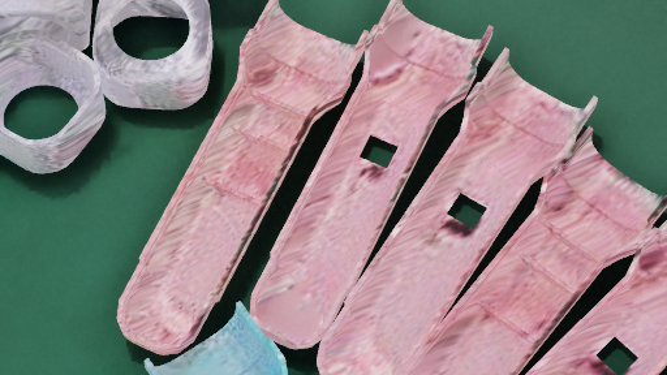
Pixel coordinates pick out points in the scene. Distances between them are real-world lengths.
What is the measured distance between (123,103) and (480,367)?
10.4 cm

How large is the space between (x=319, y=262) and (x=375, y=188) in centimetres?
2.2

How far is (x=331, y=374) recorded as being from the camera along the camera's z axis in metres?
0.427

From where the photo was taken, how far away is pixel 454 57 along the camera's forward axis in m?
0.469

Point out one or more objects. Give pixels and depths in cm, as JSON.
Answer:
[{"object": "pink shell", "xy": [598, 207], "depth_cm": 45.3}, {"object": "white head ring", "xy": [73, 69], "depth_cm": 46.1}]

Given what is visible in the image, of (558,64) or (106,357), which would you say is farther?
(558,64)

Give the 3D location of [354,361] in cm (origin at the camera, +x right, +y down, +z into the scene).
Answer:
(0.5, 3.8, 43.6)

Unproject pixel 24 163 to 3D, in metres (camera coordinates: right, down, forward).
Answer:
(-0.070, -0.005, 0.453)

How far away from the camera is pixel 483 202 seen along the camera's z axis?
17.78 inches

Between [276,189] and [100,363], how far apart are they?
0.180 ft

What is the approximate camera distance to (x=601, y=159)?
45.7cm

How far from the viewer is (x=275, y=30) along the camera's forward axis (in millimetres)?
469

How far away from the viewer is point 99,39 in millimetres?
455

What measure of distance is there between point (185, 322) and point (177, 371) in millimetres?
12

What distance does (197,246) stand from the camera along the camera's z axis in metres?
0.448

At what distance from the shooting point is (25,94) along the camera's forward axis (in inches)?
18.39

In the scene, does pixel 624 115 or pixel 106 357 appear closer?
pixel 106 357
